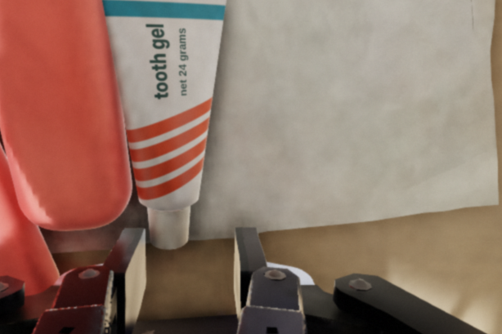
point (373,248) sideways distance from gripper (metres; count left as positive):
-0.070
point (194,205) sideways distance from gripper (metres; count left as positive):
-0.001
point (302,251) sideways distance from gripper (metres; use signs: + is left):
-0.042
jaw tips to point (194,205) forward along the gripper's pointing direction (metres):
0.007
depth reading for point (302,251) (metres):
0.157
